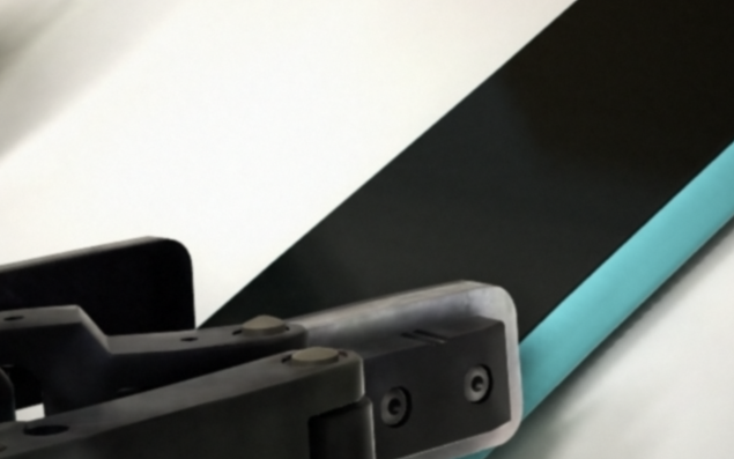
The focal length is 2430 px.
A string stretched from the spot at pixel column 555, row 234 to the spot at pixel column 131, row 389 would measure 9.1cm.
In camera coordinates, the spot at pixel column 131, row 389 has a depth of 29.4cm.
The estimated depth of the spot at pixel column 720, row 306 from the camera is 34.8cm.
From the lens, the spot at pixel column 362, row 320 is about 31.2cm away.
